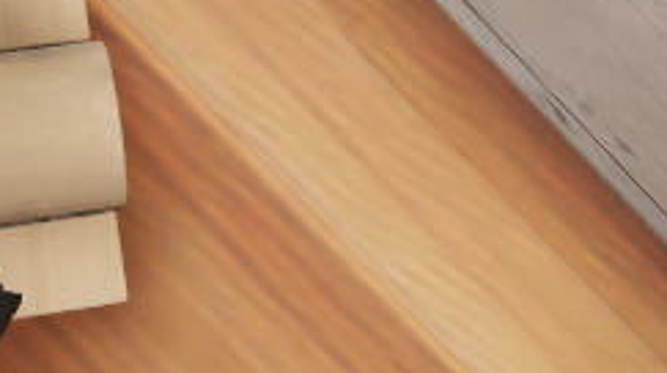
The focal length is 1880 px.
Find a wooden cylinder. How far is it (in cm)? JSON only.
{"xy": [56, 135], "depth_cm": 30.2}
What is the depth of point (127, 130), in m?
0.349
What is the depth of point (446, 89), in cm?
36.3
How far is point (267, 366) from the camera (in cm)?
34.9
